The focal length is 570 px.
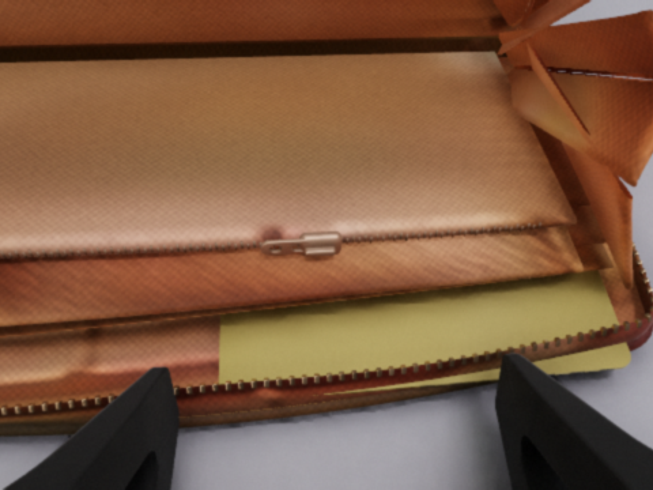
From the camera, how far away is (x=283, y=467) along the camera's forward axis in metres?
0.114

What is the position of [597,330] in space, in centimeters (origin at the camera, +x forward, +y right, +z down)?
(12.2, 5.9, 1.8)

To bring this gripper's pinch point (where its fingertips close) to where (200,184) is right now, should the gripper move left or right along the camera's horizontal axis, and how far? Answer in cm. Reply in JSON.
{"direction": "left", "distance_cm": 3.0}

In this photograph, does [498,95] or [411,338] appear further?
[498,95]

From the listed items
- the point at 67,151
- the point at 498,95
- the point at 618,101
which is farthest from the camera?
the point at 498,95

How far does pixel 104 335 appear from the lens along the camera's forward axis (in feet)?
0.413

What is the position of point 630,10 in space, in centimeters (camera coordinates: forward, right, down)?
(19.8, 10.7, -8.2)

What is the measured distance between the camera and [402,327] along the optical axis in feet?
0.405

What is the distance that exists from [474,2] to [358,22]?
0.106ft

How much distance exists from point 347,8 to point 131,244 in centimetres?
8.7

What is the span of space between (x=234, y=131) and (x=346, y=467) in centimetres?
8.0

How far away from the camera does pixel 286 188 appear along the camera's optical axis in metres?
0.128

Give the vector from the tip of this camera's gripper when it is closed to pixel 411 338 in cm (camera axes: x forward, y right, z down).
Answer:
(1.1, 1.6, -0.7)

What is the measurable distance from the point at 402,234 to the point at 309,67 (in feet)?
0.207

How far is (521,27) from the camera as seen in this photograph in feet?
0.485

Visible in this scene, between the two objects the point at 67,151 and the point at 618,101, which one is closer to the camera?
the point at 618,101

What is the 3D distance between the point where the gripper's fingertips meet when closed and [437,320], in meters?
0.028

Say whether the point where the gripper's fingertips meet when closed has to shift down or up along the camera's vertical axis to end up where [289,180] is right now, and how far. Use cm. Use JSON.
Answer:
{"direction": "up", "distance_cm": 4.1}

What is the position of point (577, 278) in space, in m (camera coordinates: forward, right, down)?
(0.129, 0.057, 0.008)

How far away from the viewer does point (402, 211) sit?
4.89 inches

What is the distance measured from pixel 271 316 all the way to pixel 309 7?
3.32 inches

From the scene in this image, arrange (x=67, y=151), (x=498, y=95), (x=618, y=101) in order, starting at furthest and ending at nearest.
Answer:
(x=498, y=95) > (x=67, y=151) > (x=618, y=101)

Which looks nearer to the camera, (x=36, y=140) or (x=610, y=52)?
(x=610, y=52)

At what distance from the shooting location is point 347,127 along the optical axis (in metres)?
0.142

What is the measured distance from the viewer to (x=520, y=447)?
0.324 ft

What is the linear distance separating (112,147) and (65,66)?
40 mm

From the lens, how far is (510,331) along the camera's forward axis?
0.122m
